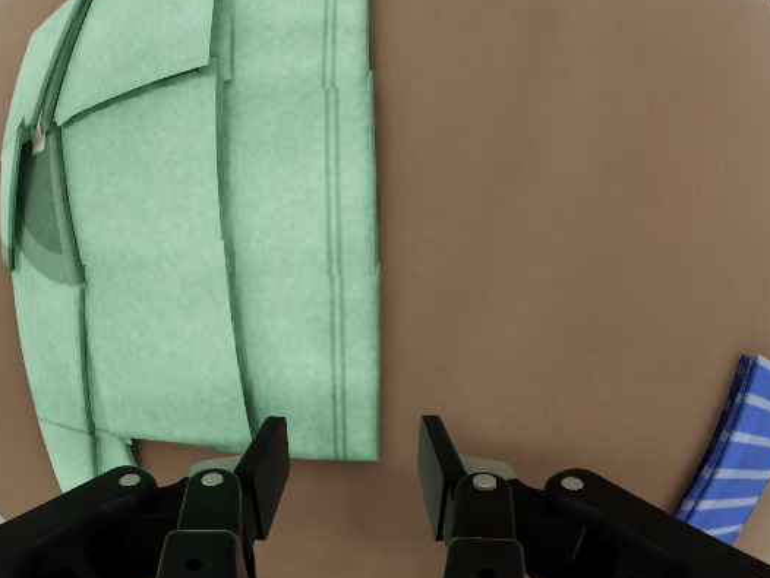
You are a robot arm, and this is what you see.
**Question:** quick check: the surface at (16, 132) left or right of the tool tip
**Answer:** left

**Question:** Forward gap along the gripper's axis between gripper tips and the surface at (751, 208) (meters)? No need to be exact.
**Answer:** 0.03 meters

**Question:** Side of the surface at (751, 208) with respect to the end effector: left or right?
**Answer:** right

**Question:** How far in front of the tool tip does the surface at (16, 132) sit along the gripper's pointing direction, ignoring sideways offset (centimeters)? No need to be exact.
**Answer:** 1 centimeter

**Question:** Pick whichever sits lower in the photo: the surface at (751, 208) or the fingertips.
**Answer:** the fingertips

